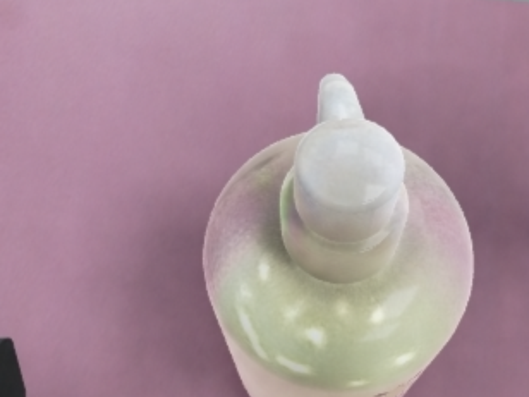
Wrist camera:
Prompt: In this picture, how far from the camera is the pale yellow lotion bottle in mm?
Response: 175 mm

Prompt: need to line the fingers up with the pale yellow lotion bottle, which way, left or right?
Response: right

